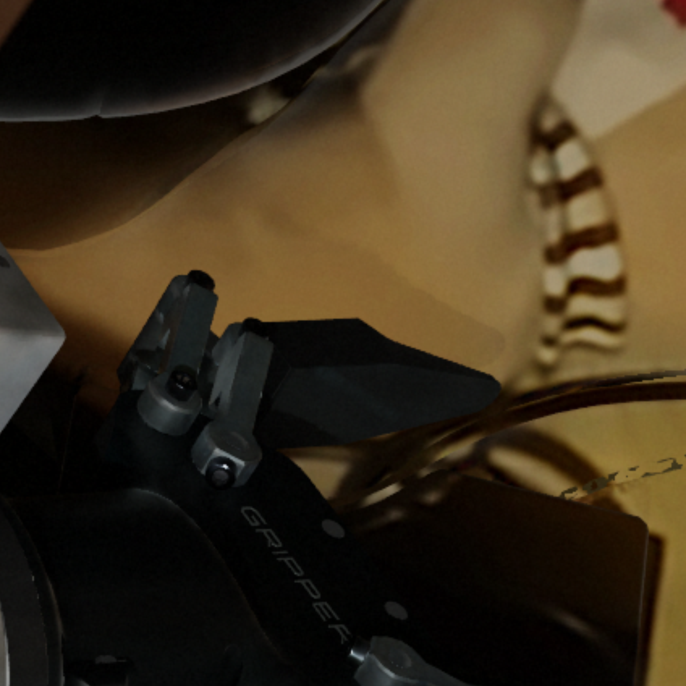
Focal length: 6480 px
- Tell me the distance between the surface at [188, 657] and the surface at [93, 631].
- Around 21 millimeters
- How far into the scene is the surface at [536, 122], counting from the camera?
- Around 1235 millimeters
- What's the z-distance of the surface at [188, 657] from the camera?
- Around 1055 millimeters
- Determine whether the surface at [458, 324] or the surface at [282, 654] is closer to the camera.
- The surface at [282, 654]
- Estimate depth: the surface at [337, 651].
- Around 1084 millimeters
